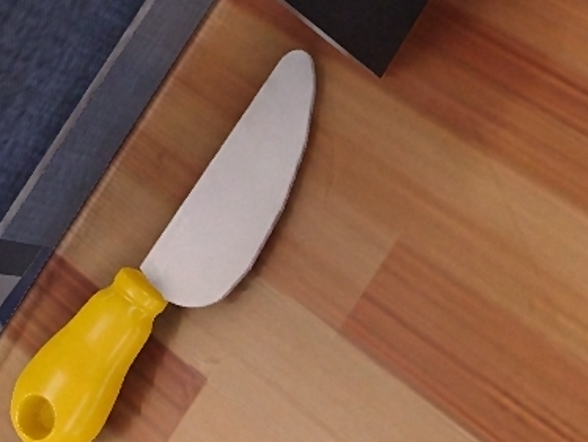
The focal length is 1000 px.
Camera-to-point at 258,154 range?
The distance between the camera and the point at 258,154 comes out to 27.2 cm.
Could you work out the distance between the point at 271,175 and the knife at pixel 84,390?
Between the point at 271,175 and the knife at pixel 84,390, the distance is 7.5 cm.
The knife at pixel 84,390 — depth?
The range from the camera to the knife at pixel 84,390 is 27.0 cm.
